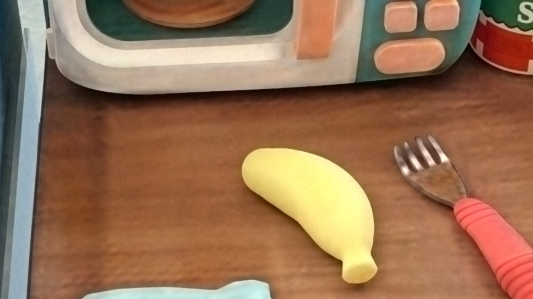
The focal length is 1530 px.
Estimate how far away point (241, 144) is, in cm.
78.5
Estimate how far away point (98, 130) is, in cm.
79.1
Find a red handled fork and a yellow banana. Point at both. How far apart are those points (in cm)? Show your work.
Red handled fork: pixel (517, 264), depth: about 70.1 cm
Yellow banana: pixel (294, 172), depth: about 72.9 cm
Gap across the image: about 11.1 cm
Depth gap = 72.9 - 70.1 = 2.8 cm
Straight-line distance = sqrt(gap across the image^2 + depth gap^2) = sqrt(11.1^2 + 2.8^2) = 11.4 cm
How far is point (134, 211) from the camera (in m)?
0.748
